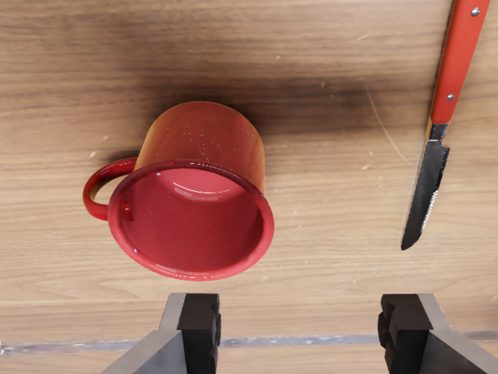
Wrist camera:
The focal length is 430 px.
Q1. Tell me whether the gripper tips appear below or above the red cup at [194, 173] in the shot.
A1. Below.

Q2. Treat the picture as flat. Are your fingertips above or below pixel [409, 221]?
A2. Below.

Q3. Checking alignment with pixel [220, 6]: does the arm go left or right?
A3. left

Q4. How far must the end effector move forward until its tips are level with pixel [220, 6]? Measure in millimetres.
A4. 160

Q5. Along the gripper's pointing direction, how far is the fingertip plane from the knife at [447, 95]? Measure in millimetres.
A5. 161

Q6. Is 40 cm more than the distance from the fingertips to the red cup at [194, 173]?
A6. Yep.

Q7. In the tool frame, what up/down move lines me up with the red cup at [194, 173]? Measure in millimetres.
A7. 36 down

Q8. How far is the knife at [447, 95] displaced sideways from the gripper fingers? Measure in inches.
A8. 4.0 to the right

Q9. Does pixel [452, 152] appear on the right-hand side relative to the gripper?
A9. Yep.

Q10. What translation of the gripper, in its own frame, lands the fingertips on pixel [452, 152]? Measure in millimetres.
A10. 121 to the right; 20 down; 182 forward

